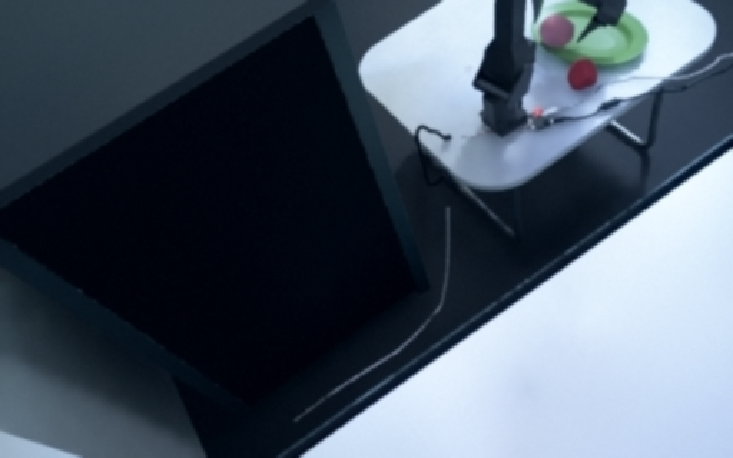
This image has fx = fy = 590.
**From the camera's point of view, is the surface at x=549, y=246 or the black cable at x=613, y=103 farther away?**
surface at x=549, y=246

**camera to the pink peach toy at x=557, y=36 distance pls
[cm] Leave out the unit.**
111.6

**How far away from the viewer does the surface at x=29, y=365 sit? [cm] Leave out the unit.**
83.3

